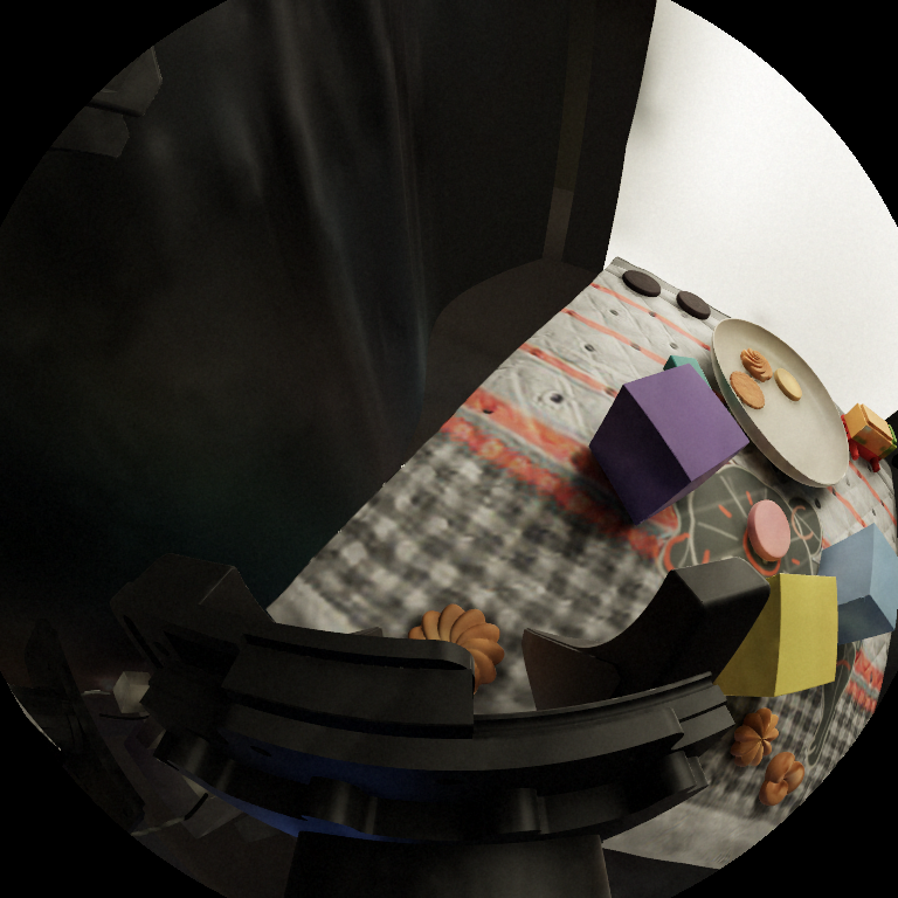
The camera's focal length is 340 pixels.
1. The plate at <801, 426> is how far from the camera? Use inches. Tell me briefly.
Depth: 8.3 inches.
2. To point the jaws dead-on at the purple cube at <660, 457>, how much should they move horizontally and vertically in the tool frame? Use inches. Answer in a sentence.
It's 3.9 inches right and 3.0 inches up in the gripper's frame.
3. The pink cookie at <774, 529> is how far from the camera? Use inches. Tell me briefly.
Depth: 6.3 inches.
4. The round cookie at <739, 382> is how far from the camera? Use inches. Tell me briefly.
Depth: 9.1 inches.
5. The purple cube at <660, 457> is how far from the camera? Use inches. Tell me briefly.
Depth: 5.7 inches.
